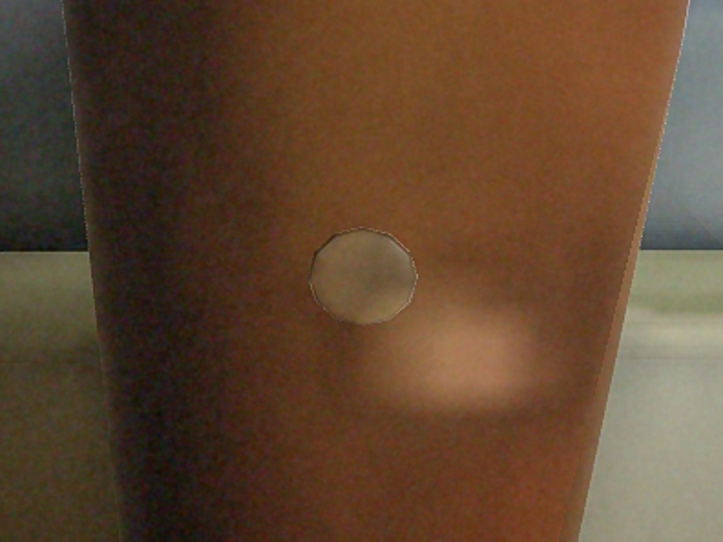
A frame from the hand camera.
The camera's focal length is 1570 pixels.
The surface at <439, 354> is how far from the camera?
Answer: 0.082 meters.
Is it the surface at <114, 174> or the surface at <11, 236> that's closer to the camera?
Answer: The surface at <114, 174>.
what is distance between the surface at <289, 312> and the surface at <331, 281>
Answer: 0.003 meters.
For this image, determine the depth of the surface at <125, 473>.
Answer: 0.090 meters.
